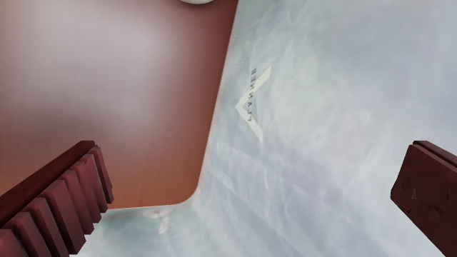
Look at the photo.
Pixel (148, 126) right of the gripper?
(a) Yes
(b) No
b
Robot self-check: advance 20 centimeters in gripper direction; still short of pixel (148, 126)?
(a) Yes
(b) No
a
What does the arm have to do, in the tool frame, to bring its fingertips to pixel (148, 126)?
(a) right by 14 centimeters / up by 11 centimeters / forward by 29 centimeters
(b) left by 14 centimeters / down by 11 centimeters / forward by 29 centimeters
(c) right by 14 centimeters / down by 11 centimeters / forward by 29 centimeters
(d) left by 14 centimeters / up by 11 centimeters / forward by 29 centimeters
b
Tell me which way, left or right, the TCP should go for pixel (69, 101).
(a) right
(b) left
b
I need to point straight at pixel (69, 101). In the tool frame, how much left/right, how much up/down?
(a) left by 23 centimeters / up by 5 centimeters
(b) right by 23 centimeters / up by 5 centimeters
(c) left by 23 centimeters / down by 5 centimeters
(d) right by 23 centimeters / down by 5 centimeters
c
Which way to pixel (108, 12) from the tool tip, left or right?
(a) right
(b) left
b
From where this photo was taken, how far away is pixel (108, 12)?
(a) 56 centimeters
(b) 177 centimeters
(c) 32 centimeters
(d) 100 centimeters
c
